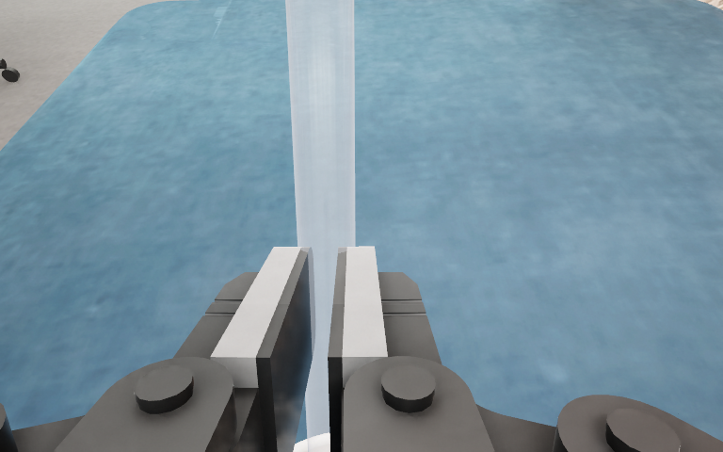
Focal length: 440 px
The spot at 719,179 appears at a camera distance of 30.7 cm.
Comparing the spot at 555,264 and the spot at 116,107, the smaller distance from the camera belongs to the spot at 555,264.
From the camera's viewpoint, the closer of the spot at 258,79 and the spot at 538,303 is the spot at 538,303.
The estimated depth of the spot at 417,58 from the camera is 43.0 cm.
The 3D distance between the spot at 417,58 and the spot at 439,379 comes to 42.9 cm.
